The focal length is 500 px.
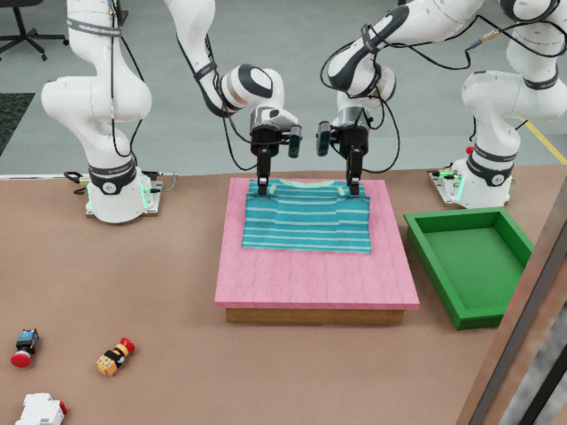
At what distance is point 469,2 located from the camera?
1.056 m

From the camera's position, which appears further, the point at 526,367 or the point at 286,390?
the point at 286,390

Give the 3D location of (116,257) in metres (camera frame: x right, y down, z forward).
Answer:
(-0.432, 0.116, 1.305)

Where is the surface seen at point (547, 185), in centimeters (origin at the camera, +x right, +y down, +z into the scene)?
(84.1, -8.6, 161.1)

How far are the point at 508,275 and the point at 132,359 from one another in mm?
926

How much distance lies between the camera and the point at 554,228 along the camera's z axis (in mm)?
275

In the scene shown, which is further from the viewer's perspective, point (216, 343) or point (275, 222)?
point (275, 222)

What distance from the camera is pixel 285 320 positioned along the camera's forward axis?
114.1 cm

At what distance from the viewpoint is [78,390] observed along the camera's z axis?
100.4cm

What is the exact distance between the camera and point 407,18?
3.661 feet

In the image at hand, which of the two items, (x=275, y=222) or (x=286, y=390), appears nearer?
(x=286, y=390)

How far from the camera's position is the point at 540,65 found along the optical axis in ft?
3.824

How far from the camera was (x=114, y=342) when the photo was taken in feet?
3.598

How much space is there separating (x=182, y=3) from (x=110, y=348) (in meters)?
0.810

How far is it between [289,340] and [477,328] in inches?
16.99

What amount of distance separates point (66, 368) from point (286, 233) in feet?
1.856

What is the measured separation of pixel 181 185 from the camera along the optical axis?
1.563 meters
